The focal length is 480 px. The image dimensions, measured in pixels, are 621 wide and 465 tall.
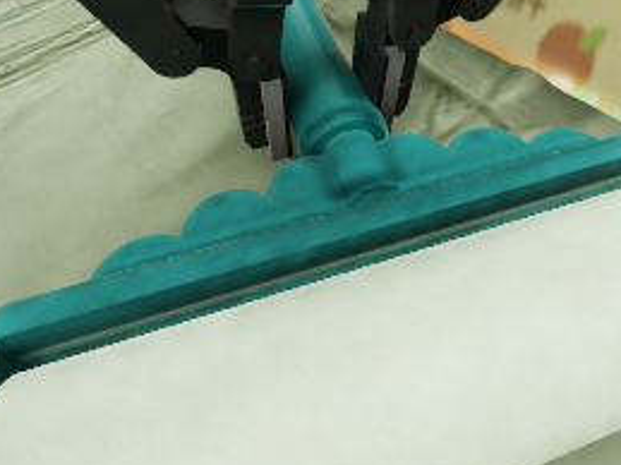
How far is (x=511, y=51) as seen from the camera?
0.590 feet

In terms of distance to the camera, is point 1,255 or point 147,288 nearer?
point 147,288

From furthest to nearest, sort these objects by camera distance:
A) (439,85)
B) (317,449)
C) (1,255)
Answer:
(439,85)
(1,255)
(317,449)

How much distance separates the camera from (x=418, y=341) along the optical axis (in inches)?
3.36

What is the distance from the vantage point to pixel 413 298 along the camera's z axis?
90 mm

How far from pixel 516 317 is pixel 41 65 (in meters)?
0.20

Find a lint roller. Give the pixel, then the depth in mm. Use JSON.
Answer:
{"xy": [533, 310], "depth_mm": 87}

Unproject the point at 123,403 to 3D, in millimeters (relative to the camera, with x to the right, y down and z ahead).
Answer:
(-28, 25, 83)

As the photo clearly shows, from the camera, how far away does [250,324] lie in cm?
9.1

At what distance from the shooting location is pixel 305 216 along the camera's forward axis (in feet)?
0.40

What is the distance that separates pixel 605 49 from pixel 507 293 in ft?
0.39

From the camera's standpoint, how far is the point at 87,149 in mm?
168

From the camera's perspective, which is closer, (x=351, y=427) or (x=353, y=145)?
(x=351, y=427)

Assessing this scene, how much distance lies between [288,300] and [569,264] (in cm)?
5.3

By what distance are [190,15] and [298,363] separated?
80 millimetres

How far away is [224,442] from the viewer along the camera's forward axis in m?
0.08

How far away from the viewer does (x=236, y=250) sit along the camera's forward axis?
0.10m

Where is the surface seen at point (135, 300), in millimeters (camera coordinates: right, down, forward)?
(-33, 11, 98)
